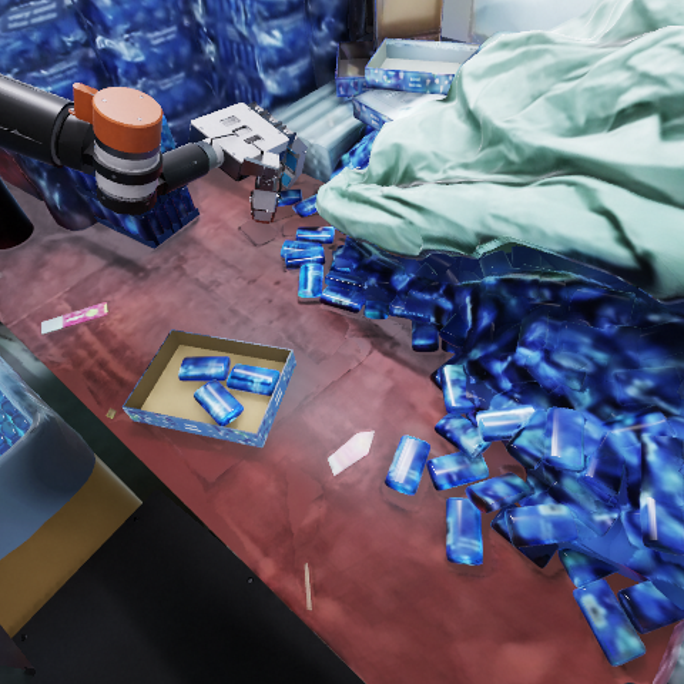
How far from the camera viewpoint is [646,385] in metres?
0.493

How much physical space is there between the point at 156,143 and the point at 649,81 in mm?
511

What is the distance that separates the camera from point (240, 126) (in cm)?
73.9

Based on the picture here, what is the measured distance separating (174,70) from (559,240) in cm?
79.3

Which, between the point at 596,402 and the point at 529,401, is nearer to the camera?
the point at 596,402

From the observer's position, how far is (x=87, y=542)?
3.079ft

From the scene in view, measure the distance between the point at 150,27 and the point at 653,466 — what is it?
38.77 inches

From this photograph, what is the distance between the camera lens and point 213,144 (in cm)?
69.3

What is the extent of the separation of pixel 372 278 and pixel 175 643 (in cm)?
64.3

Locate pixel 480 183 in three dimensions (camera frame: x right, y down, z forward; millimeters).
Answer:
(155, -178, 531)

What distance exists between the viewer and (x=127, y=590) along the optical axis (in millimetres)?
856

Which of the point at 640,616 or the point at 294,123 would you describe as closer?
the point at 640,616

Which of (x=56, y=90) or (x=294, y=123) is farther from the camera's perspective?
(x=294, y=123)

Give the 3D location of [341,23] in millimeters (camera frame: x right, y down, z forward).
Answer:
(0, -629, 937)

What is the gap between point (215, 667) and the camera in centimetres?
77.7

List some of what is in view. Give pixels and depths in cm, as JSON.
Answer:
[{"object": "red lid water bottle", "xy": [6, 228], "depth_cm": 85.4}]

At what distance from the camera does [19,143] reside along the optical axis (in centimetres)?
54.0

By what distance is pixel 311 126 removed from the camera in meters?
0.883
